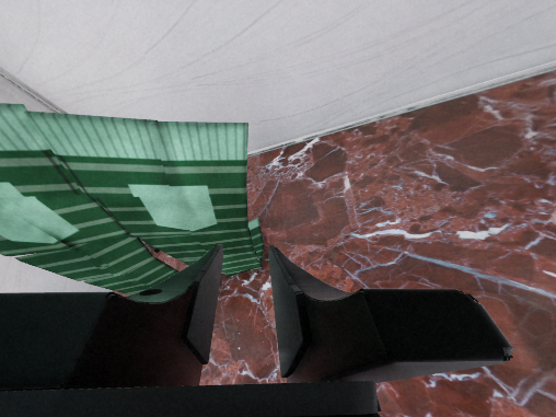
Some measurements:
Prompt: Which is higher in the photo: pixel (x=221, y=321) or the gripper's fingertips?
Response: the gripper's fingertips

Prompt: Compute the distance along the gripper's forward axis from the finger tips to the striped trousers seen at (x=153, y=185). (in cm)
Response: ~7.2 centimeters

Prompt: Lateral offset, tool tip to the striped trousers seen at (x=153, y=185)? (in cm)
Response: left by 8.7 centimeters

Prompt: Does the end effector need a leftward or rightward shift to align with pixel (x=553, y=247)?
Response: right

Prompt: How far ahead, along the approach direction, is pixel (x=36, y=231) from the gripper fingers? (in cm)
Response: ~5.4 centimeters

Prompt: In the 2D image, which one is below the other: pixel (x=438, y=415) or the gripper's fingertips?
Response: pixel (x=438, y=415)

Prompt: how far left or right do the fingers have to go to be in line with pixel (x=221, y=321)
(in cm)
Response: left by 7.1 centimeters

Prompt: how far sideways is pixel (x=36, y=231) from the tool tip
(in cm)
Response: left by 21.4 centimeters

